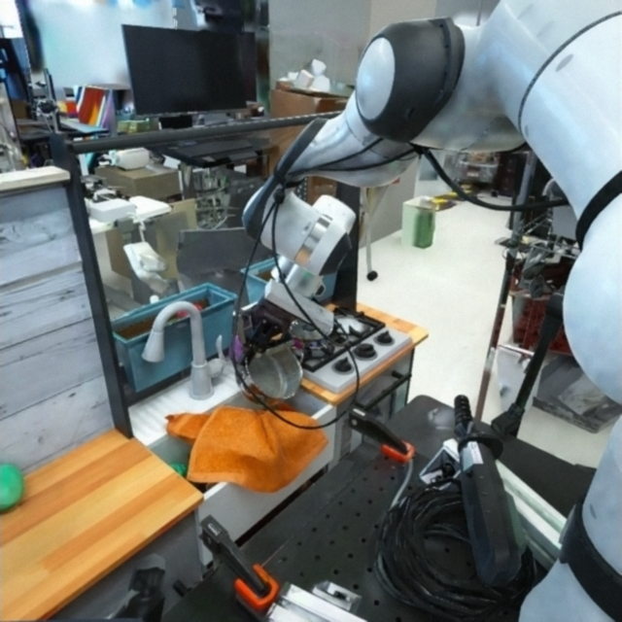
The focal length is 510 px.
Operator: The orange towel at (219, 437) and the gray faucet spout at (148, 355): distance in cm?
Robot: ~19.1 centimeters
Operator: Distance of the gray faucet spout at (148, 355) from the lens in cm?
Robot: ~89.9 centimeters
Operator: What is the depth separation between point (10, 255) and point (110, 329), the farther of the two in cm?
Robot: ~11.5 centimeters
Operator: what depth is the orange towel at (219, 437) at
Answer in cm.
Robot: ~89.4 centimeters
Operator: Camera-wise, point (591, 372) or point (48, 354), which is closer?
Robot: Point (591, 372)
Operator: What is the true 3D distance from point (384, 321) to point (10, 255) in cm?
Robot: ~88.1 centimeters
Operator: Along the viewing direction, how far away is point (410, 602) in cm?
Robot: ~50.0 centimeters
